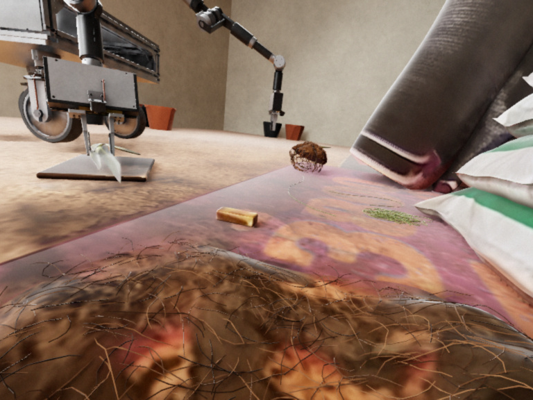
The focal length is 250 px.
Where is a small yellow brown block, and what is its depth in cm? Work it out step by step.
Location: (225, 214)
Edges: (216, 212), (257, 220)
Span in the image = sqrt((257 - 216)**2 + (220 - 212)**2) = 42 px
Physical span ~ 5.5 cm
Distance = focal length * physical span / span in the image = 250 * 5.5 / 42 = 32.7 cm
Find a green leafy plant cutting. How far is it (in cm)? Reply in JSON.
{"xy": [100, 152], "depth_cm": 51.6}
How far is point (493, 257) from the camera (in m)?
0.277
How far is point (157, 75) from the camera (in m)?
1.005
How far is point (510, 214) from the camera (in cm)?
29.7
